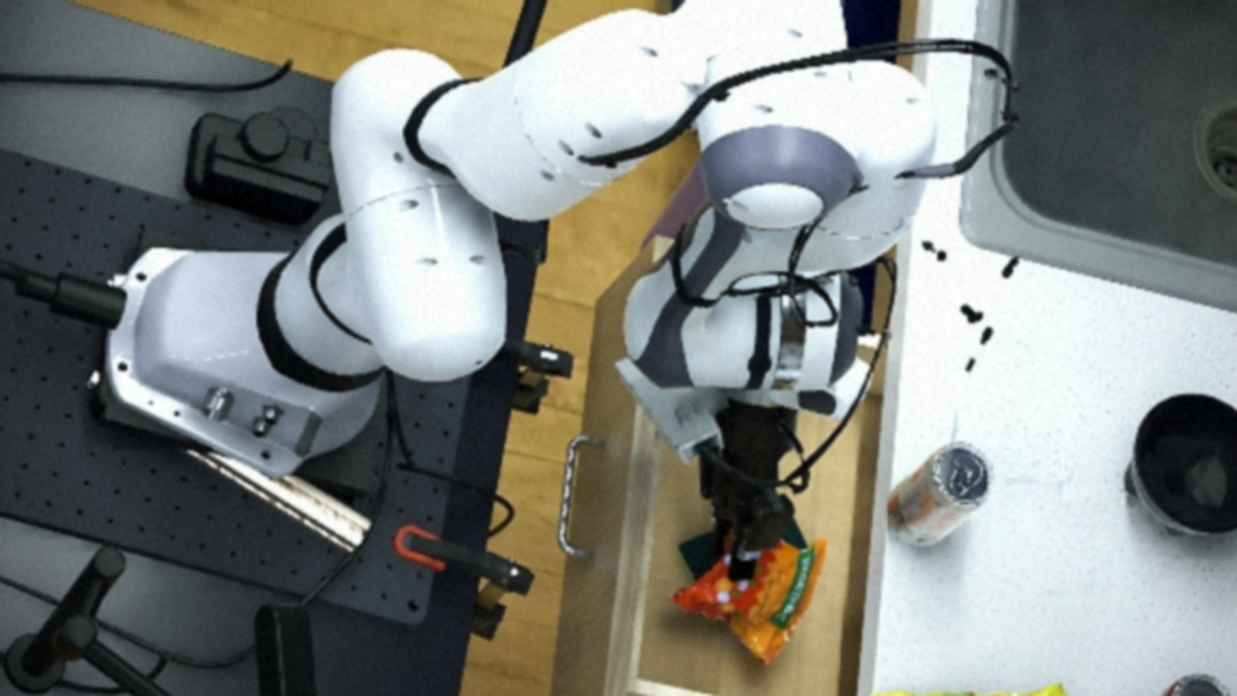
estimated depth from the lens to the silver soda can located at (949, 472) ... 4.22 m
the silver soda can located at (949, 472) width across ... 0.06 m
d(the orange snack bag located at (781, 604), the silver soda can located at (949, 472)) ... 0.20 m
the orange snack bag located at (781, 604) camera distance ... 4.31 m
